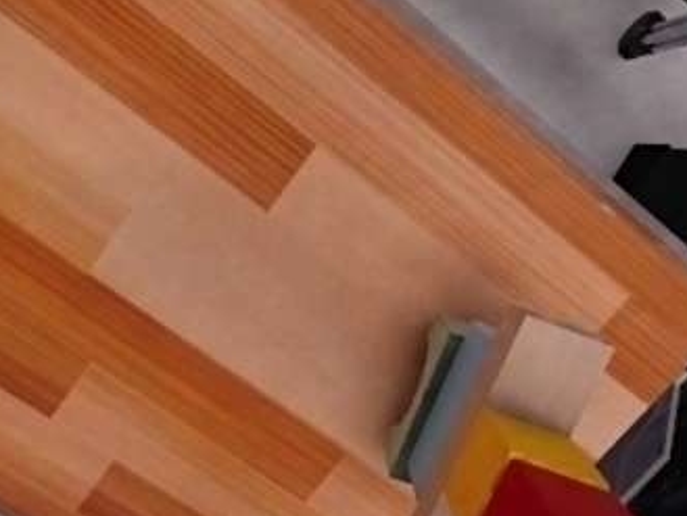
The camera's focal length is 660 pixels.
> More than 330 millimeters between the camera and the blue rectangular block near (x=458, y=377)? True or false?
false
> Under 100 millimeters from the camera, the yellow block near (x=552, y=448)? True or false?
false
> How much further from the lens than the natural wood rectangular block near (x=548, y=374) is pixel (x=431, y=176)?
around 62 millimeters
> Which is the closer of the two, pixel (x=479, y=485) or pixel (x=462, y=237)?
pixel (x=479, y=485)
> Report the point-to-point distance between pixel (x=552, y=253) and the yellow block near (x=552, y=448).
around 100 millimeters
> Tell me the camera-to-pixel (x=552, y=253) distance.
around 256 millimeters
